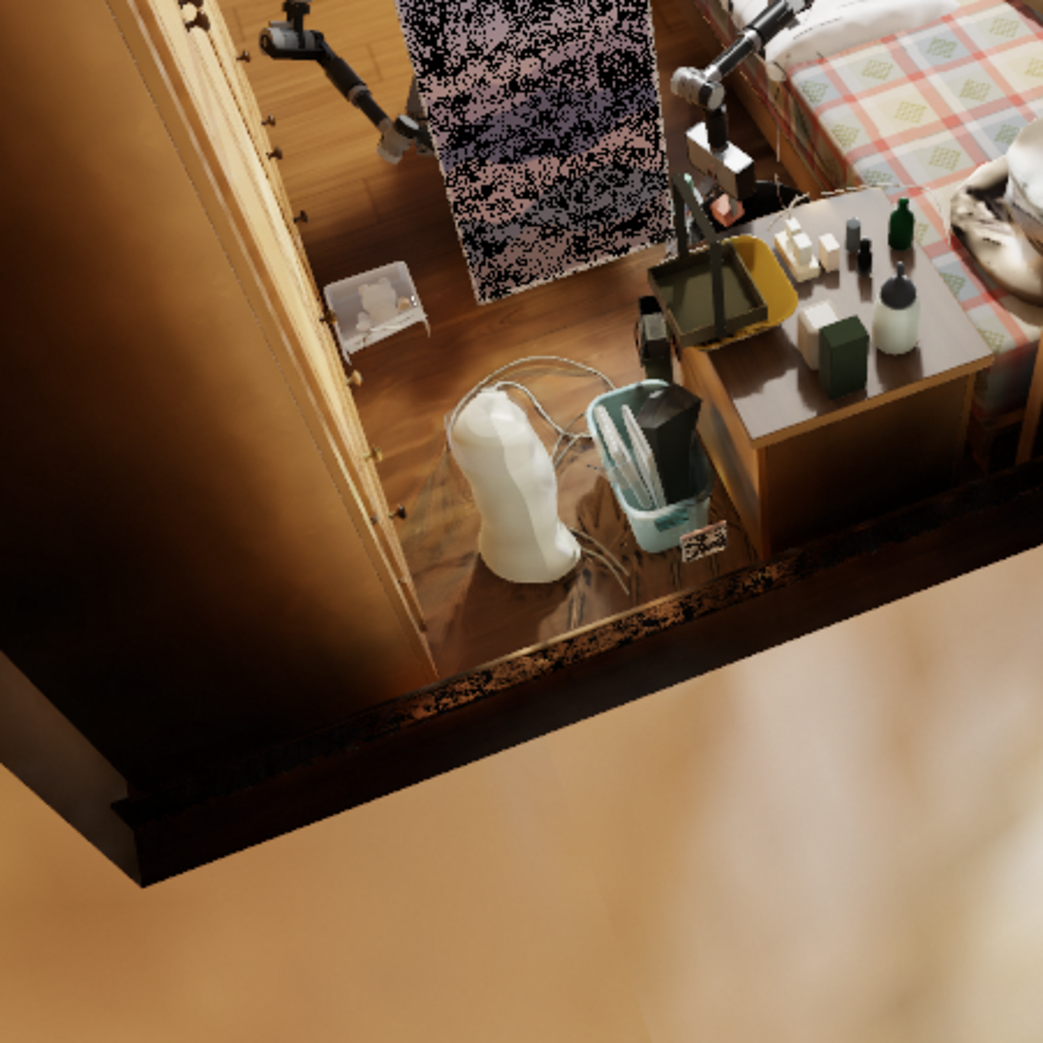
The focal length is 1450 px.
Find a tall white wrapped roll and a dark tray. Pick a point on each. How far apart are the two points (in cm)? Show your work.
Tall white wrapped roll: at (516, 479), depth: about 260.8 cm
Dark tray: at (697, 306), depth: about 255.9 cm
Difference across the image: about 44.7 cm
Depth difference = 260.8 - 255.9 = 4.9 cm
Distance = sqrt(difference across the image^2 + depth difference^2) = sqrt(44.7^2 + 4.9^2) = 45.0 cm
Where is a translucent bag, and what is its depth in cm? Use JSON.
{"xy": [375, 313], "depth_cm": 329.0}
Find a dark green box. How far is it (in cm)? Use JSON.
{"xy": [840, 364], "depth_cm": 242.7}
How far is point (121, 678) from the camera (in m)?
2.397
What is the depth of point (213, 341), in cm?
190.1
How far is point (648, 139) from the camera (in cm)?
180.0
